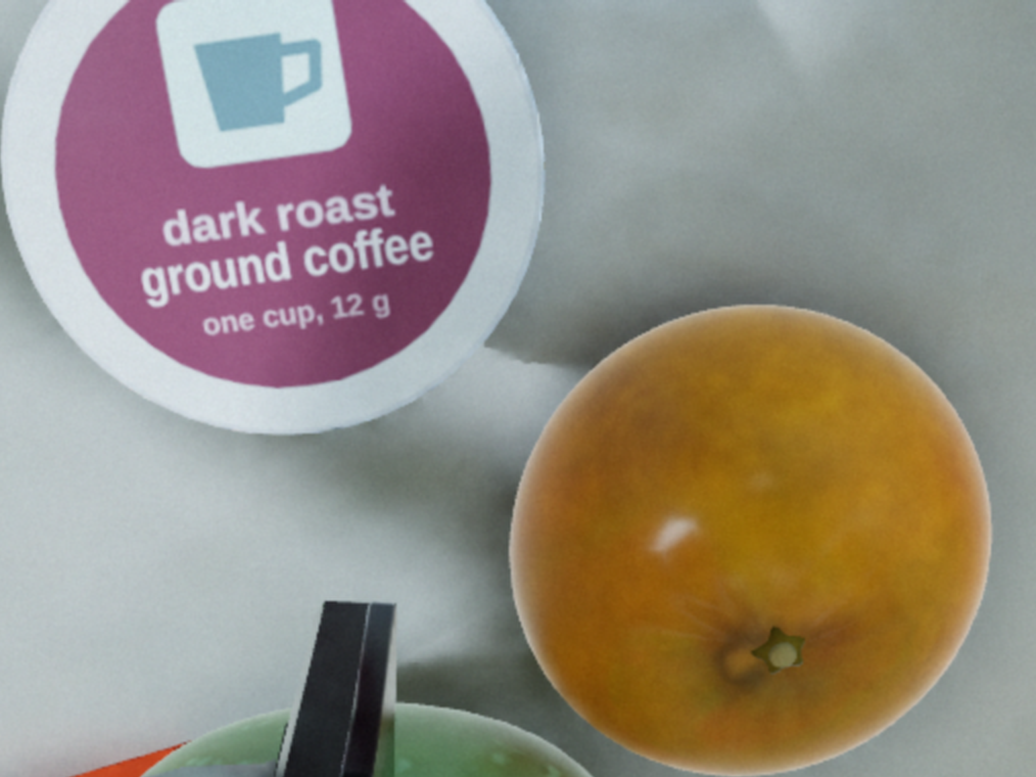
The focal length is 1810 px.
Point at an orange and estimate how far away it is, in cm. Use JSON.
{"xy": [844, 540], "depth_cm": 17.9}
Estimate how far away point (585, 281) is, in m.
0.22
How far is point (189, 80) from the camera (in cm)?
16.5
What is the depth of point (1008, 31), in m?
0.21
